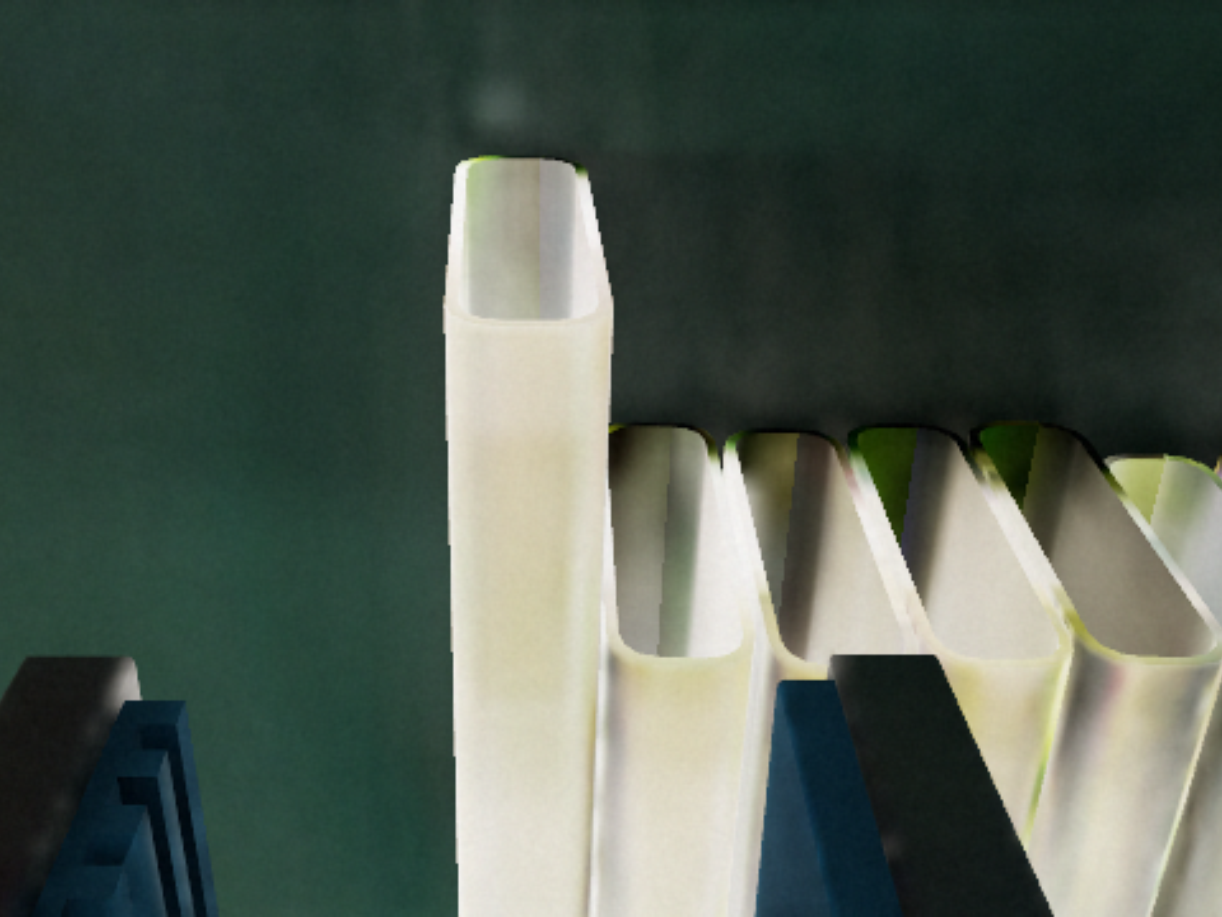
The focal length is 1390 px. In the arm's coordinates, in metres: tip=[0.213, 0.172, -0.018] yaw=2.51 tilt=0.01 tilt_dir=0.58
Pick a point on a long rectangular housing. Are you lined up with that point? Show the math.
Long rectangular housing: at (530, 610)
Where the gripper would land: (501, 570)
Gap right in the image ≈ 0.003 m
Gap up in the image ≈ -0.004 m
Image right, in the arm's axes = (cos(yaw), sin(yaw)) = (cos(2.51), sin(2.51)) = (-0.807, 0.590)
Image up, in the arm's axes = (-sin(yaw), cos(yaw)) = (-0.590, -0.807)
Move = gap right × image right + gap up × image up = 0.003 × (-0.807, 0.590) + (-0.004) × (-0.590, -0.807) = (0.000, 0.005) m
Target = tip + move = (0.213, 0.172) + (0.000, 0.005) = (0.213, 0.177) m
Distance to move = √(0.000² + 0.005²) = 0.005 m
Lined up (within 0.02 m)? 0.005 < 0.02, so yes
